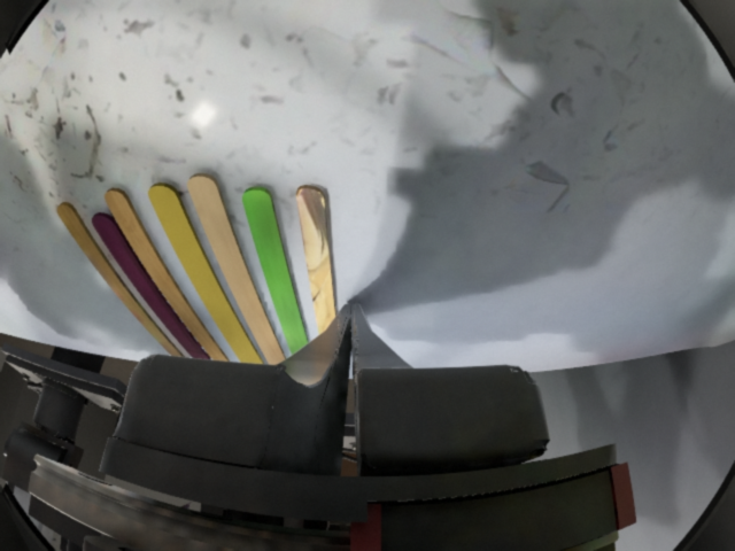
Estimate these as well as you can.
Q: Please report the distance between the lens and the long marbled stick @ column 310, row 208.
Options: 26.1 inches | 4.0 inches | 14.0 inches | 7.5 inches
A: 4.0 inches
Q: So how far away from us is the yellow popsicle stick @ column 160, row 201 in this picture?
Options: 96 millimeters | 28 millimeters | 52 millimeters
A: 96 millimeters
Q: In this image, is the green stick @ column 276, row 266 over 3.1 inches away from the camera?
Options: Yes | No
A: Yes
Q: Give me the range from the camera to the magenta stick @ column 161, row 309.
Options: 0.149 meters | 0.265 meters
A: 0.149 meters
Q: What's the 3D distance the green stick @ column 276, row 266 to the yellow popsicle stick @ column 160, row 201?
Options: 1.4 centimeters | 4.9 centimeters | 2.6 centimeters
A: 4.9 centimeters
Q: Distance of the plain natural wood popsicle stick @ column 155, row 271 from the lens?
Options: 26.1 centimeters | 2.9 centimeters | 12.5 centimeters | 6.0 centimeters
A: 12.5 centimeters
